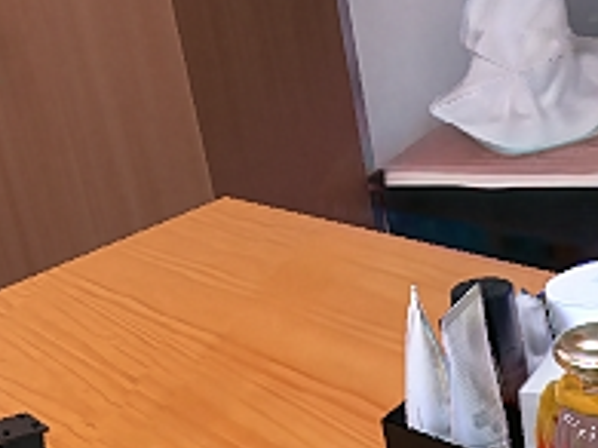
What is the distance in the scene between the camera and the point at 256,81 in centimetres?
207.3

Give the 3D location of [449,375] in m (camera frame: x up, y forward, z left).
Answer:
(-0.083, 0.633, -0.078)

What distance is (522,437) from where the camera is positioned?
69.3 centimetres

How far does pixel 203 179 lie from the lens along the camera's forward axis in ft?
6.488

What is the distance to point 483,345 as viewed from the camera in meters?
0.647

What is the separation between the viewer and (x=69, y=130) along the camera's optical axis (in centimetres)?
210.7

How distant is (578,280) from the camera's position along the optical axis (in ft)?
2.440

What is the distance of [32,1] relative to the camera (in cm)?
203.0

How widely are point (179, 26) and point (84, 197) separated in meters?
0.444

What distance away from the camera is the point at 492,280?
691mm

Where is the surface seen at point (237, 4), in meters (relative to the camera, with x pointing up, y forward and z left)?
(0.388, 2.019, 0.114)
